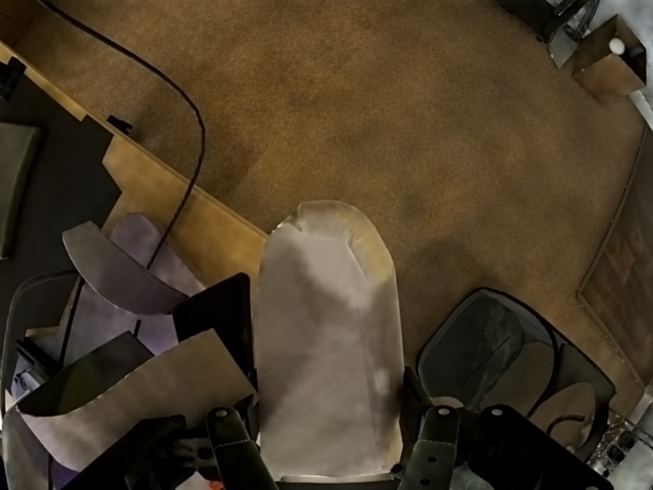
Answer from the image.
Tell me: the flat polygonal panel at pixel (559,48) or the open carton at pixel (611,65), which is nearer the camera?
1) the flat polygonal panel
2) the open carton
2
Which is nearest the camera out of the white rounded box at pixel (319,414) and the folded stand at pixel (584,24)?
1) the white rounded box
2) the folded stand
1
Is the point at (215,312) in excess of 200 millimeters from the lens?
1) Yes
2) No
2
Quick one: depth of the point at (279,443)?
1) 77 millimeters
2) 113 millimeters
2
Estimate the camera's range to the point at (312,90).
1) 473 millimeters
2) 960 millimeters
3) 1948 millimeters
2
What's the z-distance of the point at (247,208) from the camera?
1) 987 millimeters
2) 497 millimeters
1
